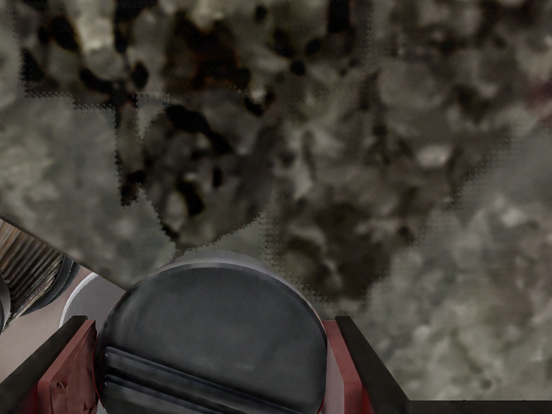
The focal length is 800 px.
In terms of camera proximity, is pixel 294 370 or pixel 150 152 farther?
pixel 150 152

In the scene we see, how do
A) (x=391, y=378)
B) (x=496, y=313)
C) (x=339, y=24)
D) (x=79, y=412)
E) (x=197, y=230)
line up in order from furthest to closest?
1. (x=496, y=313)
2. (x=197, y=230)
3. (x=339, y=24)
4. (x=79, y=412)
5. (x=391, y=378)

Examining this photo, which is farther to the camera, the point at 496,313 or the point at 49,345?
the point at 496,313

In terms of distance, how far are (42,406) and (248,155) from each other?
0.337ft

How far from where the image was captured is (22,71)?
20.5 cm

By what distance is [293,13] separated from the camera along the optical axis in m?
0.205

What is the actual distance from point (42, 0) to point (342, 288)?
11.8 centimetres

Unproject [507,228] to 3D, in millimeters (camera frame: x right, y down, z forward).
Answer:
(68, 6, 237)

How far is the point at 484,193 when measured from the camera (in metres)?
0.231

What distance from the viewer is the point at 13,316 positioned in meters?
0.347

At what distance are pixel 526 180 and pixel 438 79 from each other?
0.135 feet

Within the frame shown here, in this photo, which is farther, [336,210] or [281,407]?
[336,210]

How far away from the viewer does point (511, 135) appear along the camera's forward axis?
0.737ft

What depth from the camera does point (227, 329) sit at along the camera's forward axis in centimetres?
16.5

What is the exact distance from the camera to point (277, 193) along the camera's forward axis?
8.89 inches

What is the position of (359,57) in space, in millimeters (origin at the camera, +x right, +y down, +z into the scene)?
(22, -40, 212)

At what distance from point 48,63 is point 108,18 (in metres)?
0.020

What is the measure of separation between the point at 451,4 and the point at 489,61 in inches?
0.75

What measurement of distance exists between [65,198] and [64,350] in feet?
0.247

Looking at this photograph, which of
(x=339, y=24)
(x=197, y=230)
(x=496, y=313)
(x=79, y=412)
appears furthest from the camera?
(x=496, y=313)

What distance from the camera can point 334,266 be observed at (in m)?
0.237

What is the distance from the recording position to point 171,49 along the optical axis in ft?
0.677

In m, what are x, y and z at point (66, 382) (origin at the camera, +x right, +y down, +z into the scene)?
(-0.038, 0.032, 0.146)
